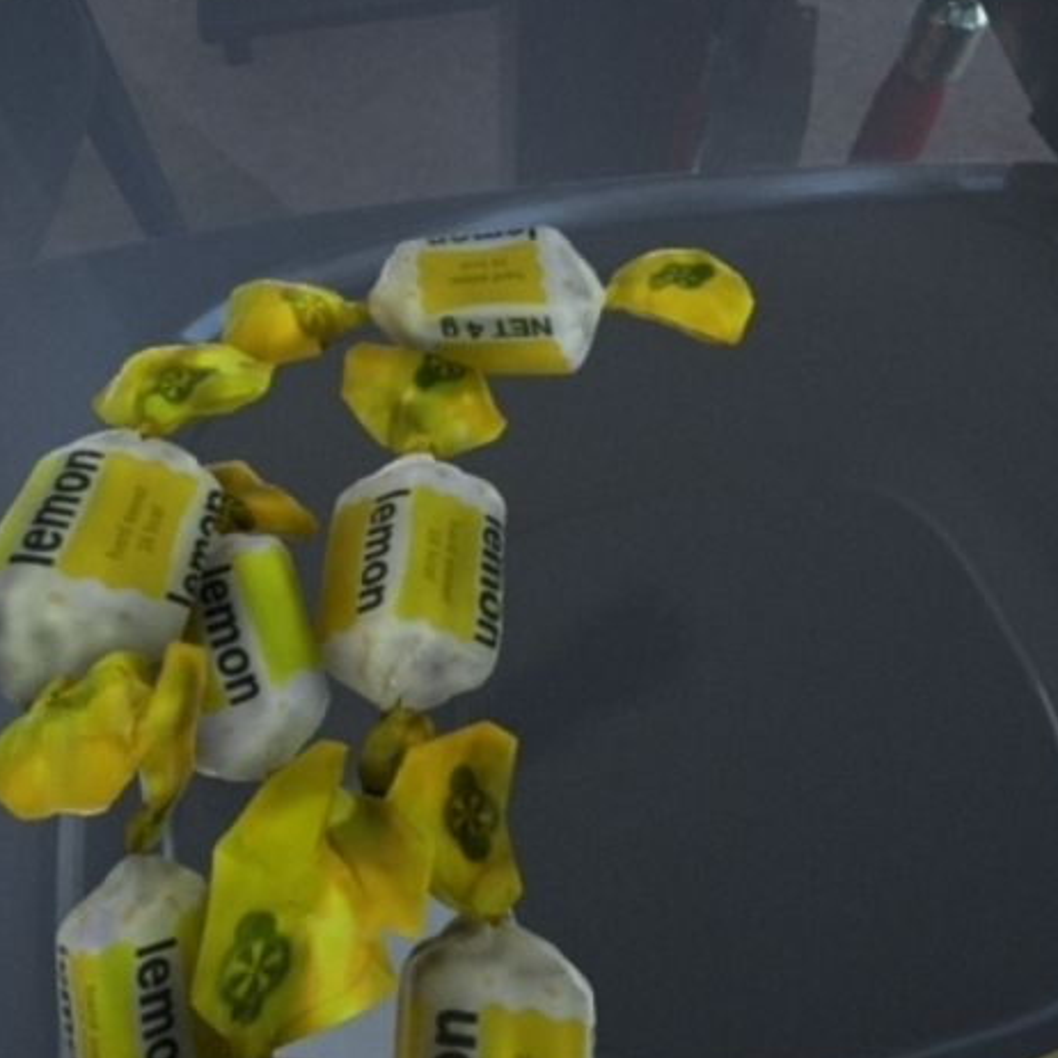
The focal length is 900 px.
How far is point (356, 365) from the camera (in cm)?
10.2
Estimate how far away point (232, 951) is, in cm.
6.7
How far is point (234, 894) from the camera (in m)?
0.070
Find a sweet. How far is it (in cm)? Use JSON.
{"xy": [271, 972], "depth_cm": 6.6}
